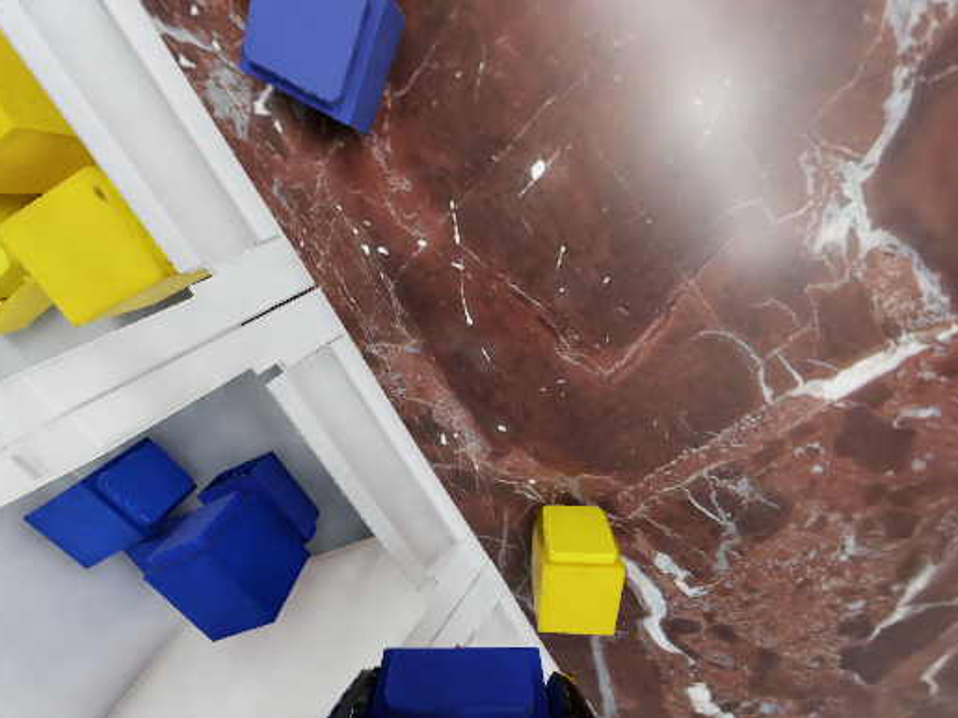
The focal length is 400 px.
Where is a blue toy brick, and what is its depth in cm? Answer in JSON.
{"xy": [227, 540], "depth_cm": 14.4}
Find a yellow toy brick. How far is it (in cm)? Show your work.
Position in the image: (577, 536)
Edge pixels: (574, 633), (581, 506)
Size in pixels = sqrt((581 - 574)^2 + (633 - 506)^2) = 127 px
Real size ≈ 5.2 cm
Depth = focal length * real size / size in pixels = 400 * 5.2 / 127 = 16.4 cm
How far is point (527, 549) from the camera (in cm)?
19.4
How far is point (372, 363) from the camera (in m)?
0.160
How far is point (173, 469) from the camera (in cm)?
17.6
